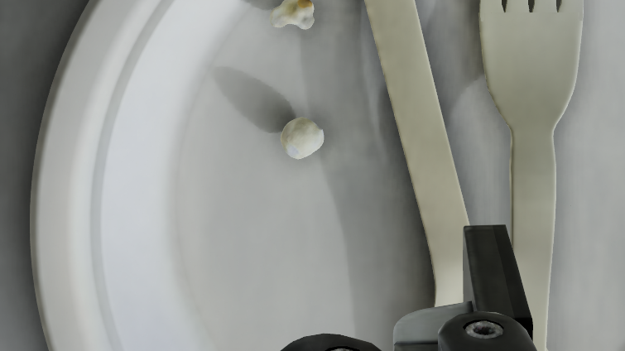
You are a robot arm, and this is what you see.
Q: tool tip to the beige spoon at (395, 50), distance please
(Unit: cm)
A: 7.8
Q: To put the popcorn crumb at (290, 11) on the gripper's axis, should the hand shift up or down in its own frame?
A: up
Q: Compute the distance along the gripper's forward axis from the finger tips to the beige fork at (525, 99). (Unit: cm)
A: 6.8
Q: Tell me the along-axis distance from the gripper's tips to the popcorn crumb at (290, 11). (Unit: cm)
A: 6.8
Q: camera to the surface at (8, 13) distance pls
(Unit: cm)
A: 23.4
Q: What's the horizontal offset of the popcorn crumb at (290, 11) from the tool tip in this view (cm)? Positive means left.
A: 5.5
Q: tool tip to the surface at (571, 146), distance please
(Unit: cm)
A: 7.7
